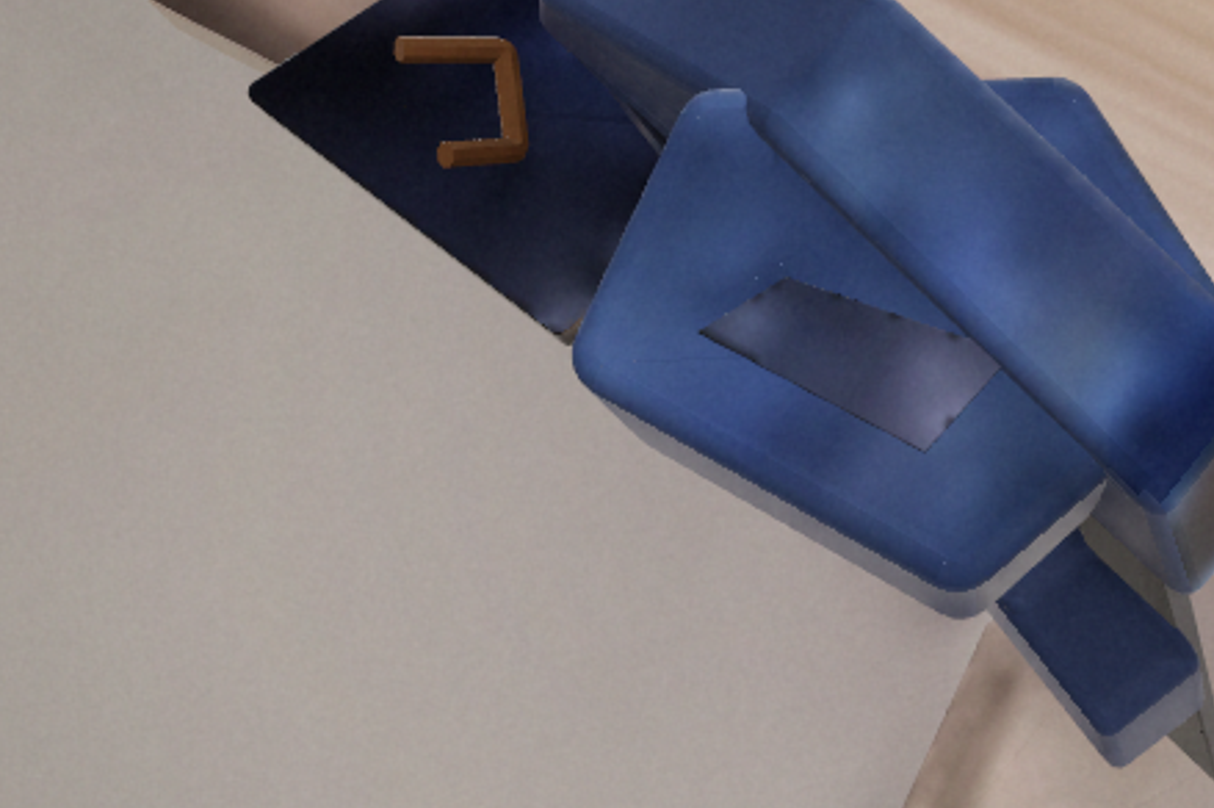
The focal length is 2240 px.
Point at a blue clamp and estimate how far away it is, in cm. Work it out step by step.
Pixel: (853, 172)
Opposite edges: (710, 481), (959, 61)
Apparent size = √((959 - 710)² + (481 - 61)²) = 488 px
Physical size ≈ 4.5 cm
Depth = focal length · physical size / apparent size = 2240 · 4.5 / 488 = 20.7 cm
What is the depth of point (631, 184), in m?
0.268
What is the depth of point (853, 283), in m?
0.200
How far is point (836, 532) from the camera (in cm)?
20.1
